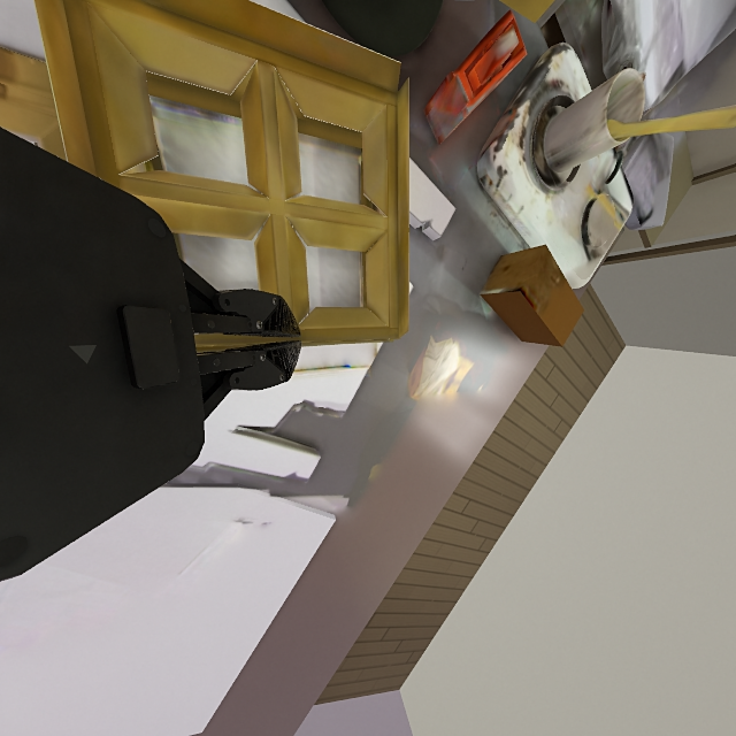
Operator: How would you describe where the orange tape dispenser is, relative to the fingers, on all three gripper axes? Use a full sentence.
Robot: The orange tape dispenser is 185 millimetres to the right, 338 millimetres up and 159 millimetres forward.
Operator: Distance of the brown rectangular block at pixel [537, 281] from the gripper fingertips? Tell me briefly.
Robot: The brown rectangular block is 390 millimetres away.
